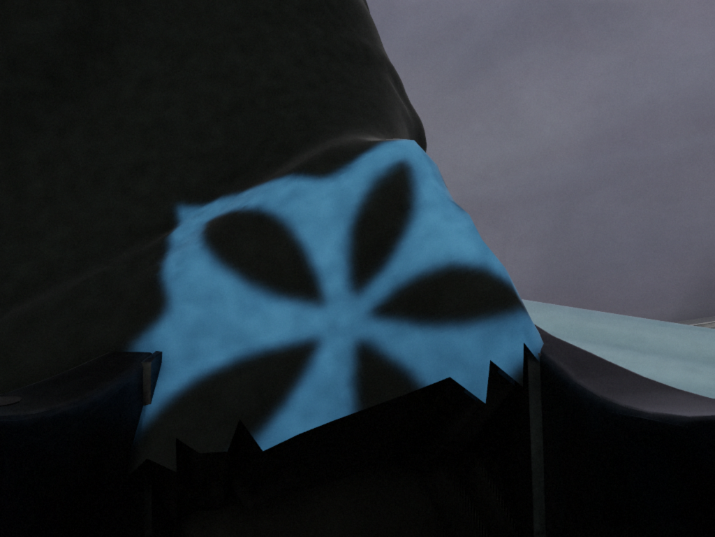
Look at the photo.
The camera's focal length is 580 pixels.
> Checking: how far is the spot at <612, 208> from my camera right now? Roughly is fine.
The spot at <612, 208> sits about 70cm away.
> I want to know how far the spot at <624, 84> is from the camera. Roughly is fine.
Roughly 60cm from the viewpoint.
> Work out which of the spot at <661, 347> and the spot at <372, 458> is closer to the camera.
That's the spot at <372, 458>.
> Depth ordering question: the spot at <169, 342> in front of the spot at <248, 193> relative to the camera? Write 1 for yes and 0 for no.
1
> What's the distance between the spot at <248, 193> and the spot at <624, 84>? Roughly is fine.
Straight line: 59cm.
